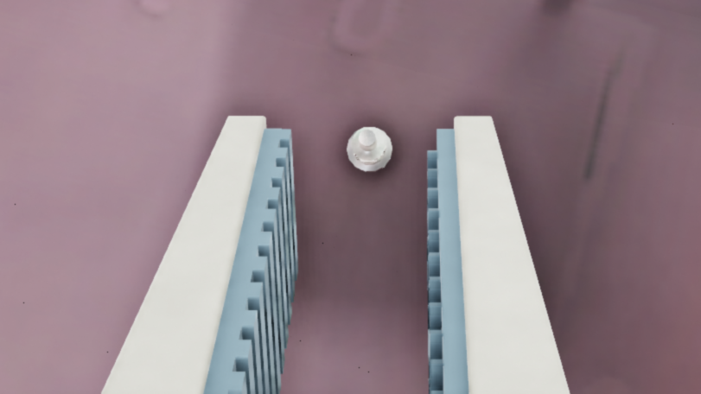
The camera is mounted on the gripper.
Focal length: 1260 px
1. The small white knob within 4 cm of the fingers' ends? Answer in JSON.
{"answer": true}
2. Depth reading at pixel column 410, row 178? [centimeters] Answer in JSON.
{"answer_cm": 17}
